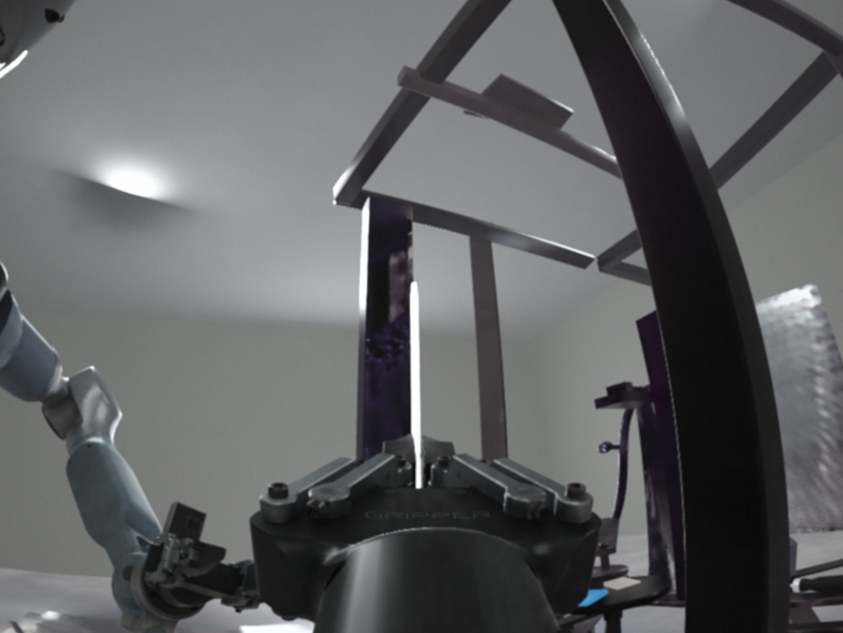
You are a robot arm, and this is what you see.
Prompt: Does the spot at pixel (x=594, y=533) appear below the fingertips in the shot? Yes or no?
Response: yes

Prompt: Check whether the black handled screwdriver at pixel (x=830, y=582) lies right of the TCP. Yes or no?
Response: yes

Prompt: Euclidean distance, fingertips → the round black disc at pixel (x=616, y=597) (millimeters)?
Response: 302 millimeters

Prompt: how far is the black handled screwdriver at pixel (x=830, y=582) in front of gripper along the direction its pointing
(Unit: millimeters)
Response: 23 millimeters

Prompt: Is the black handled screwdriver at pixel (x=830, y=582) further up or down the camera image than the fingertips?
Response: down

